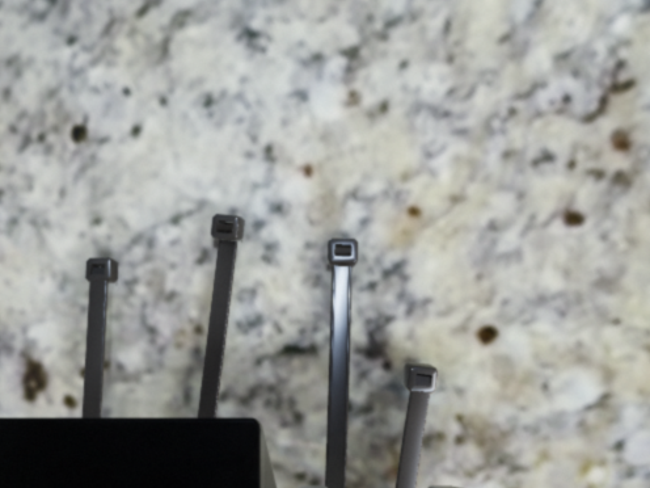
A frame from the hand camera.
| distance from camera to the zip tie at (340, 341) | 16.1cm |
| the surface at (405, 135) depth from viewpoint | 16.5cm |
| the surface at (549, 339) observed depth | 16.2cm |
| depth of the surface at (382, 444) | 16.9cm |
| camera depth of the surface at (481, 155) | 16.2cm |
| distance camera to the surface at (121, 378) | 17.9cm |
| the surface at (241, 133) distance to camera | 17.1cm |
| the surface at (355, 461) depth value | 17.0cm |
